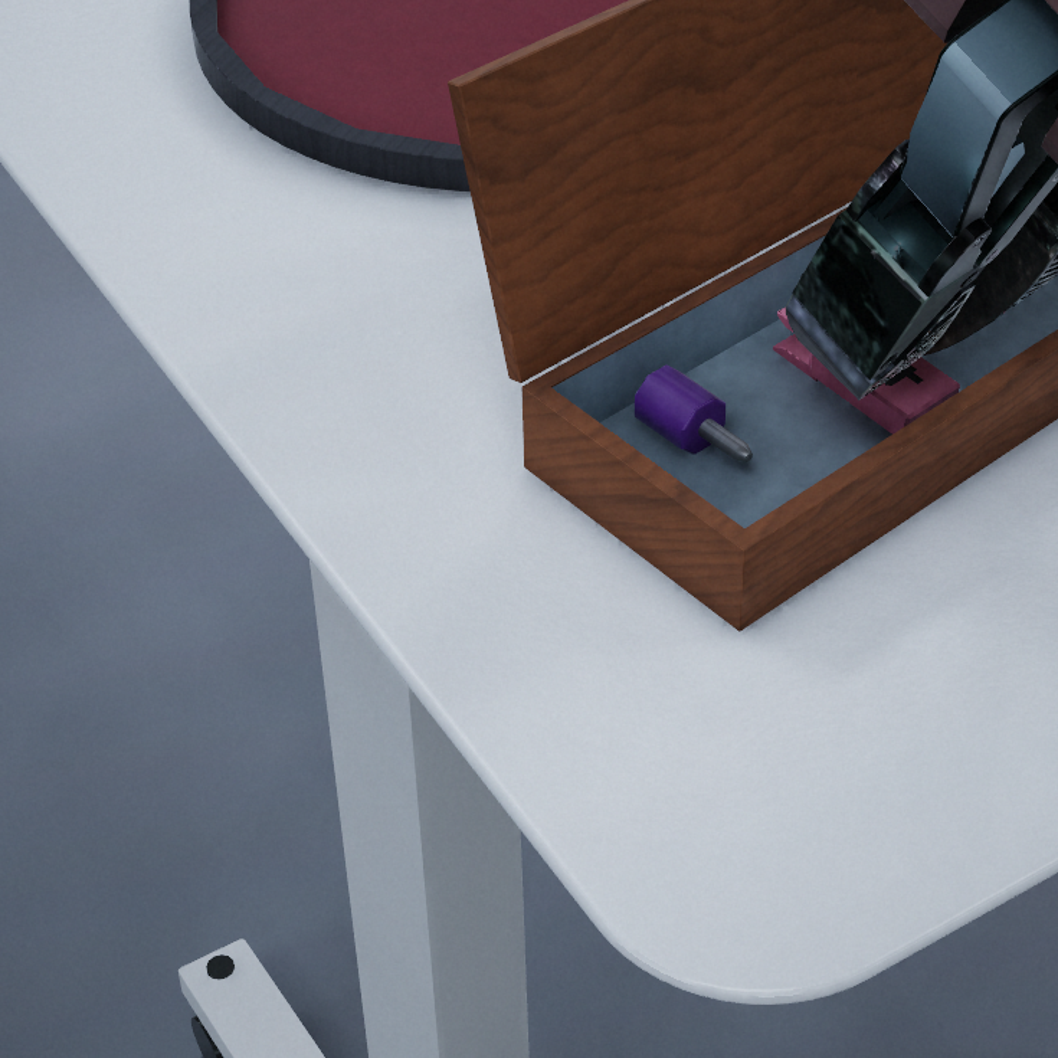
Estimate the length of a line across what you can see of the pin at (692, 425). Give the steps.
Real size ≈ 1.5 cm
Endpoints: (678, 447), (714, 394)
Apparent size = sqrt((714 - 678)^2 + (447 - 394)^2) = 64 px
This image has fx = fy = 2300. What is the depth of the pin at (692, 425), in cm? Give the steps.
Distance from the camera = focal length * real size / apparent size = 2300 * 1.5 / 64 = 53.9 cm
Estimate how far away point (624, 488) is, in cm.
53.2
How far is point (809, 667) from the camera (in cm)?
51.9
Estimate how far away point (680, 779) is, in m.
0.49
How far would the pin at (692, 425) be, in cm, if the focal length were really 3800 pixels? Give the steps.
Distance from the camera = focal length * real size / apparent size = 3800 * 1.5 / 64 = 89.1 cm
